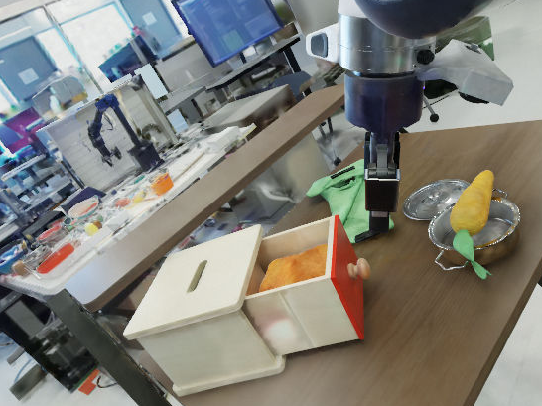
Q1. Give me the direct distance from the wooden box @ (x=219, y=312) to pixel (x=182, y=215). Measure in metres.
A1. 0.261 meters

Q2. From where this photo was taken, how far away is pixel (x=341, y=89) in metres?
A2. 0.848 meters

Q3. Which is nearer in depth, pixel (x=182, y=215) or the plush carrot @ (x=468, y=208)?
A3. the plush carrot @ (x=468, y=208)

Q4. Please compute the straight-line distance between pixel (x=337, y=387) and the plush carrot @ (x=468, y=208). Measure in metres.
A4. 0.234 meters

Q5. Tell me the distance from the camera to the wooden box @ (x=219, y=312). Measure in metres.
A5. 0.443 meters

Q6. Say the depth of pixel (x=337, y=387). Measure in metres.
A6. 0.431 meters

Q7. How far would I have to move to get from pixel (x=514, y=191) to pixel (x=376, y=82) in a straight line in metres?
A7. 0.290 meters

Q8. does the camera sit more than 0.3 meters from pixel (x=400, y=310)
Answer yes or no.
A8. yes

